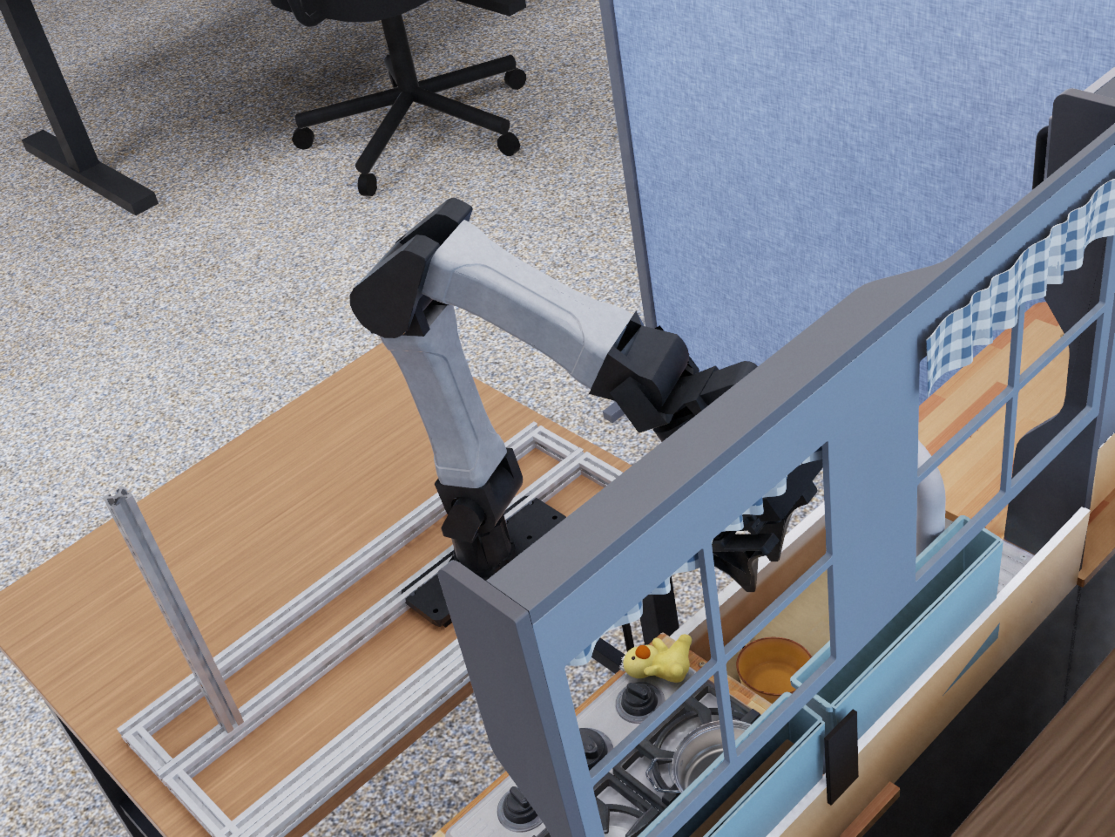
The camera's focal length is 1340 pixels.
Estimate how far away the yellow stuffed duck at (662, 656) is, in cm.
131.9
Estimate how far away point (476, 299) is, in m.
1.21
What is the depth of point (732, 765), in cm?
99.0
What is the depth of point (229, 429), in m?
2.67
